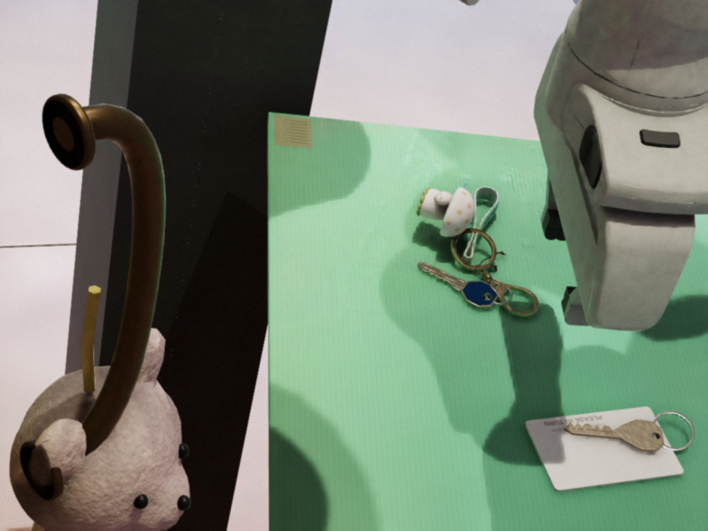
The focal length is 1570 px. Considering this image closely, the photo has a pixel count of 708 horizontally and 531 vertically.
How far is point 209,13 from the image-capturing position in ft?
3.616

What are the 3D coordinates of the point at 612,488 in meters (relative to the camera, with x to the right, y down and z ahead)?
(0.153, 0.132, 0.929)

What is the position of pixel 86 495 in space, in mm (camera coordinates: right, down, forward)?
(-74, 64, 437)

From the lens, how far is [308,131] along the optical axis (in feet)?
3.702

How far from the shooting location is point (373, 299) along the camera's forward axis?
3.322 ft

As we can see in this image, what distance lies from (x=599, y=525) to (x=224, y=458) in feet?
1.914

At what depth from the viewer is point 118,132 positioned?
0.364m

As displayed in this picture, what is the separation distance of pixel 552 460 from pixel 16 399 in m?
0.926

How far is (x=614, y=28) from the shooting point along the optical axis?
79.8cm

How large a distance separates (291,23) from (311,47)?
2.8 centimetres

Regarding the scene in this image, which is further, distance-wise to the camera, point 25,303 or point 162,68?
point 25,303

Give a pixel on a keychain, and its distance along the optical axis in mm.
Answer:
[455,214], 1040 mm

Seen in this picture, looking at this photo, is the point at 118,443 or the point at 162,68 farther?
the point at 162,68

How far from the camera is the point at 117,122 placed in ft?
1.191

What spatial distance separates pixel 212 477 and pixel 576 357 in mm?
532

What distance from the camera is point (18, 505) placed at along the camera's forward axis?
1610 mm

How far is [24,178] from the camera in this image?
6.588 ft

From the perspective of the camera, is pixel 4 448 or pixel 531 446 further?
pixel 4 448
